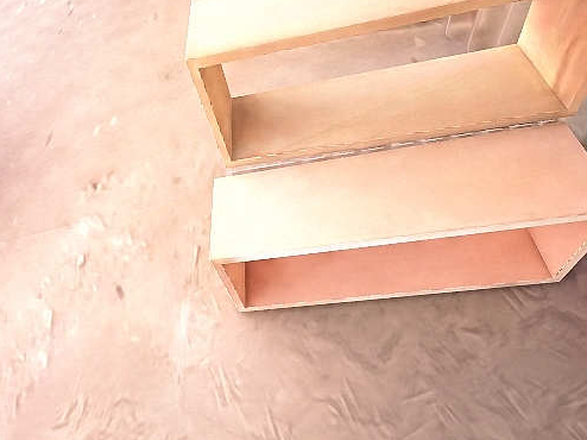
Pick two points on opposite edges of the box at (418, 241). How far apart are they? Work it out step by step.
True size ~ 18.3 cm
Edge pixels: (402, 147), (427, 293)
Size in the image = sqrt((427 - 402)**2 + (293 - 147)**2) = 148 px
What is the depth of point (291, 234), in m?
0.417
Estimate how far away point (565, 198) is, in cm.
36.8
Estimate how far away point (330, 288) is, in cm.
51.3
